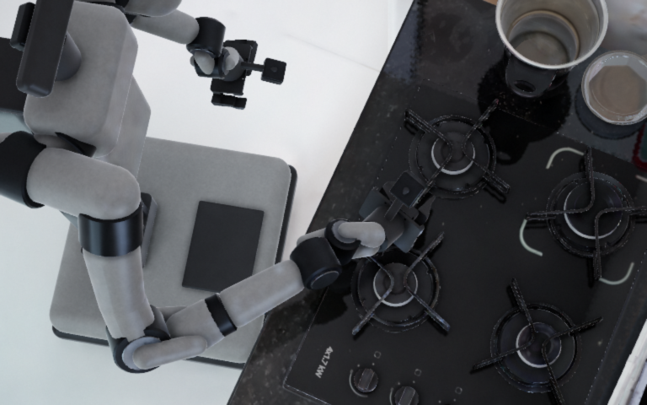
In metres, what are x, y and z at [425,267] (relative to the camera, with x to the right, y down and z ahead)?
(0.166, 0.106, 2.059)

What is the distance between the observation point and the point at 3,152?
1.742m

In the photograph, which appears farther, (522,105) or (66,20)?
(522,105)

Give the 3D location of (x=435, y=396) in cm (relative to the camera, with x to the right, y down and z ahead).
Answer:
(17.9, 30.8, 202.2)

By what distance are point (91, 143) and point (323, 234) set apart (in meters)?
0.381

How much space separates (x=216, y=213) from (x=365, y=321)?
878mm

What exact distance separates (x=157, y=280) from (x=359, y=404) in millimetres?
915

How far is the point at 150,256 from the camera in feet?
9.300

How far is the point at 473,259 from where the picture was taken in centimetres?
207.5

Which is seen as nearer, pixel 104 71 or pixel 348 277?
pixel 104 71

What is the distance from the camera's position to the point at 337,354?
204.5 cm

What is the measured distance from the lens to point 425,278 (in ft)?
6.741

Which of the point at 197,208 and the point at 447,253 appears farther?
the point at 197,208

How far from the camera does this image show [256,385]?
2043 mm

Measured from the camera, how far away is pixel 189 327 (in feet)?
6.136

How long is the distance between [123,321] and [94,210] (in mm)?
200

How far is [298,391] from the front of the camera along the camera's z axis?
2037 millimetres
